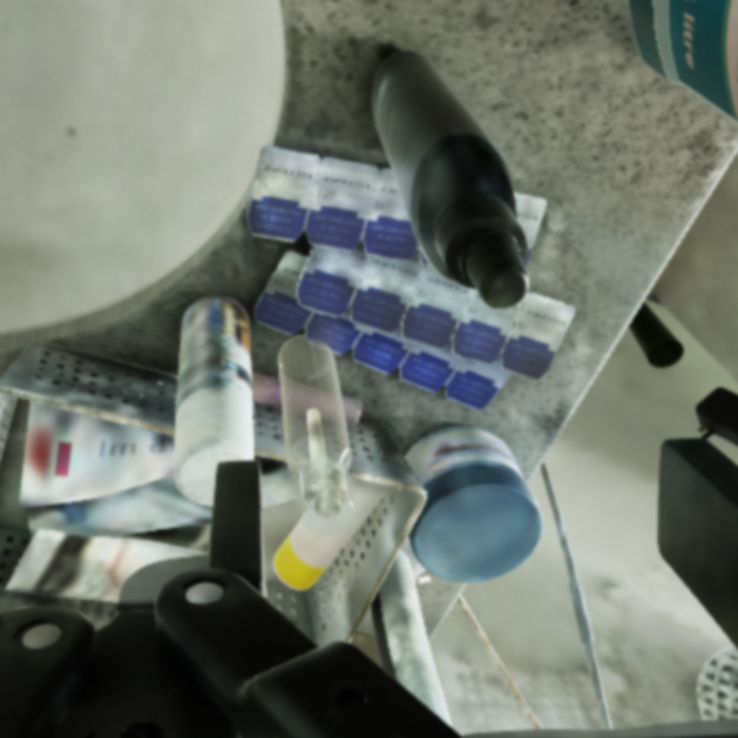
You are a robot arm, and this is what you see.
point-to-point distance the white capped small bottle at <228, 354>–the point at <249, 482> (inches) = 12
nearer of the white capped small bottle at <228, 354> and the point at <83, 649> = point at <83, 649>
depth reading for the point at <67, 305> (inches) = 20
foreground pick, the point at <249, 482> vs the point at <198, 93> = point at <249, 482>
range the point at <700, 360> to the point at <67, 305> (inches) = 40
estimated depth of the point at <526, 530> (inches) = 21
shallower of the point at <700, 360> and the point at <733, 505> = point at <733, 505>
d(the point at <198, 93>, the point at <526, 530>) (inches) = 12
